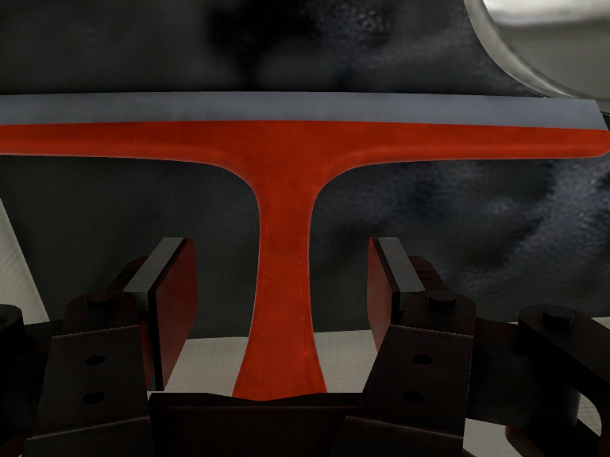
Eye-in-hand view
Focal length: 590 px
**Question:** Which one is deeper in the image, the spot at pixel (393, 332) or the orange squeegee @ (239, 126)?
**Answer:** Looks like the orange squeegee @ (239, 126).

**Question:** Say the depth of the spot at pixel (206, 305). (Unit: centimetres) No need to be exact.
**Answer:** It's 28 cm away.

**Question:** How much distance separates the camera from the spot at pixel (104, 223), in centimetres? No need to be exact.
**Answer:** Looks like 26 cm.

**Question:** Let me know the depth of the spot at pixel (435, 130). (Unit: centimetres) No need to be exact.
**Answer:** Roughly 22 cm.

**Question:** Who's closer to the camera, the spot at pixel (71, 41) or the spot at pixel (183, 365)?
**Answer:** The closer one is the spot at pixel (71, 41).

